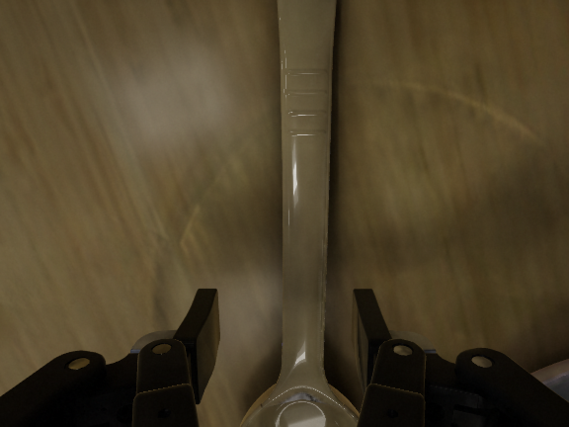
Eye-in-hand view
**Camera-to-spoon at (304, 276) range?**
6.8 inches

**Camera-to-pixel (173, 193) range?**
7.4 inches

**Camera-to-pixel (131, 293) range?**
7.8 inches

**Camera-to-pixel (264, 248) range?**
7.6 inches

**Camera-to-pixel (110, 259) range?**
7.7 inches

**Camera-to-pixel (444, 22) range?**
6.6 inches

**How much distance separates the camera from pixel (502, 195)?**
7.3 inches

